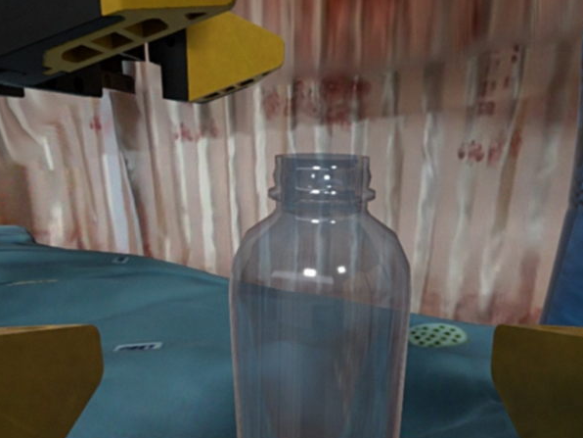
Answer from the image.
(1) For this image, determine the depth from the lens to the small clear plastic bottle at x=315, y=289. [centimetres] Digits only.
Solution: 8.1
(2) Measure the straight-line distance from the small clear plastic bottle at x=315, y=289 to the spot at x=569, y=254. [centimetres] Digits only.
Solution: 12.8
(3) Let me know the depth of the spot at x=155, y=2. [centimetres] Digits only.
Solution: 10.8
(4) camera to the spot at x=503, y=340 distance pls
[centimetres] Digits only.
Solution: 7.7
